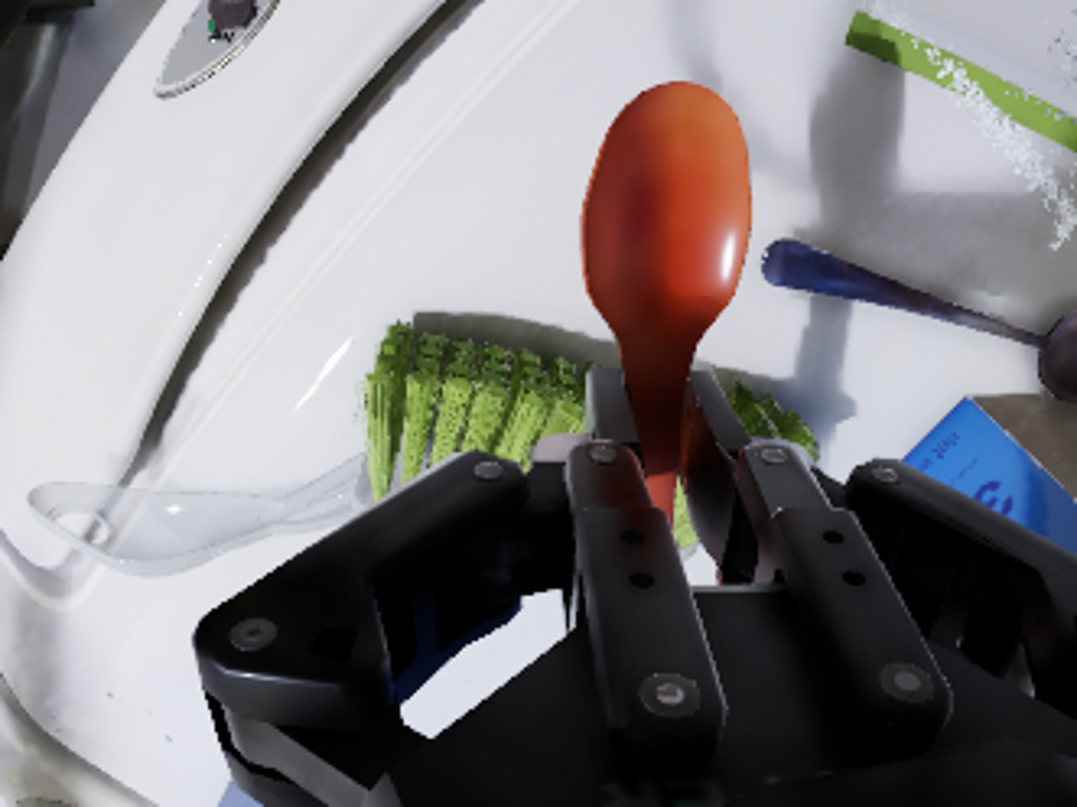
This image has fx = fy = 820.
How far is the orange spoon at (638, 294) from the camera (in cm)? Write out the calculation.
True size ≈ 2.9 cm
Edges: (583, 281), (720, 315)
Size in the image = sqrt((720 - 583)^2 + (315 - 281)^2) = 141 px
Distance = focal length * true size / size in the image = 820 * 2.9 / 141 = 16.9 cm
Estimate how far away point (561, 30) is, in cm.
23.6
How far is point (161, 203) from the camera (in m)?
0.28
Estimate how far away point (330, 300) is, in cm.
27.0
